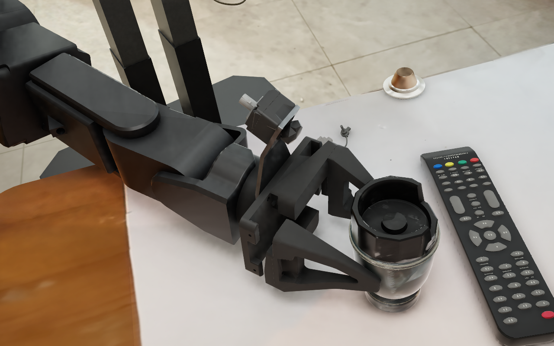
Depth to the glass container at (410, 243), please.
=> 36.4 cm.
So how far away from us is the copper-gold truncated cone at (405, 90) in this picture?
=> 61.5 cm.
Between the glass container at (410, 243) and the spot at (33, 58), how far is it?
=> 38.8 cm.
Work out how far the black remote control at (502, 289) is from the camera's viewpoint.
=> 42.1 cm.
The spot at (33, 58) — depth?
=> 53.5 cm.
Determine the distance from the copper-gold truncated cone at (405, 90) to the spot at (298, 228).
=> 28.1 cm.
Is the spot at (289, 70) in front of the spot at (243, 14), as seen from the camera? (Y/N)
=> Y.
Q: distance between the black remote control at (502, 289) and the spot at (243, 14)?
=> 197.7 cm.
